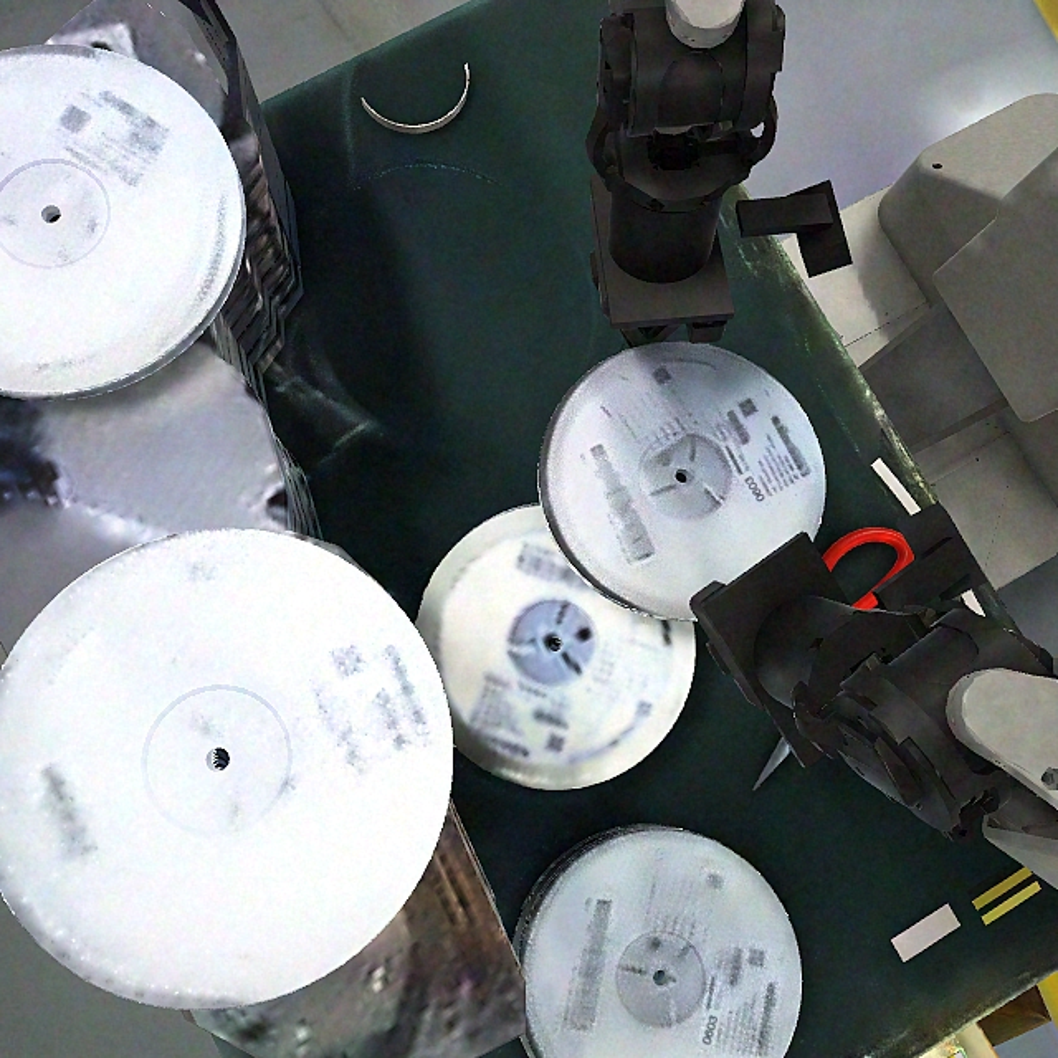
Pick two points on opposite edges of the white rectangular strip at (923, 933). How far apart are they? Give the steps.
True size ≈ 4.4 cm
Endpoints: (897, 951), (953, 914)
Size in pixels = √((953 - 897)² + (951 - 914)²) = 67 px
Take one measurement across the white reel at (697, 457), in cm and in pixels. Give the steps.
True size ≈ 17.8 cm
Endpoints: (558, 551), (791, 394)
Size in pixels = √((791 - 558)² + (551 - 394)²) = 281 px
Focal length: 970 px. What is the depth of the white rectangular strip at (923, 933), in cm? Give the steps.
Depth = focal length × true size / size in pixels = 970 × 4.4 / 67 = 63.7 cm
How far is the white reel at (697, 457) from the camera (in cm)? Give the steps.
Depth = focal length × true size / size in pixels = 970 × 17.8 / 281 = 61.4 cm
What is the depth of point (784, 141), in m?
1.500
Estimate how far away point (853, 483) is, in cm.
67.3
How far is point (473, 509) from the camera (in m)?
0.652
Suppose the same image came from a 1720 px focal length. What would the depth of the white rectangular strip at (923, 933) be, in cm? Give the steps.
Depth = focal length × true size / size in pixels = 1720 × 4.4 / 67 = 113.0 cm
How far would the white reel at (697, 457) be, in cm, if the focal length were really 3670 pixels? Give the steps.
Depth = focal length × true size / size in pixels = 3670 × 17.8 / 281 = 232.5 cm
